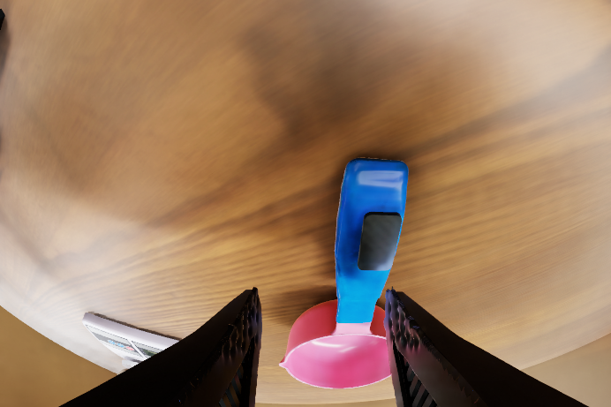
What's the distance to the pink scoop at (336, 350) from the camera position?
The camera is separated from the pink scoop at (336, 350) by 197 mm.

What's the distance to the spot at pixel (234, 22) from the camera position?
The camera is separated from the spot at pixel (234, 22) by 64 mm.

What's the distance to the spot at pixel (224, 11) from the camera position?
The camera is separated from the spot at pixel (224, 11) by 61 mm.

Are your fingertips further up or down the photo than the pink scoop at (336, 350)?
In the photo, the fingertips appear further up.

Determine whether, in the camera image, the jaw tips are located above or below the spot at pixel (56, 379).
The jaw tips appear above the spot at pixel (56, 379) in the camera image.

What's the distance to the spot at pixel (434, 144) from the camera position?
The camera is separated from the spot at pixel (434, 144) by 93 mm.

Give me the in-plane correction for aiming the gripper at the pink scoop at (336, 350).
Relative to where the gripper currently aims, the pink scoop at (336, 350) lies 7 mm to the right and 109 mm down.

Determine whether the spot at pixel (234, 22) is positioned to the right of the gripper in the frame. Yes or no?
No

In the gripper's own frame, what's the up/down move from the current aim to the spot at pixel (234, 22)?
The up/down move of the end effector in its own frame that lines it up with the spot at pixel (234, 22) is 89 mm up.

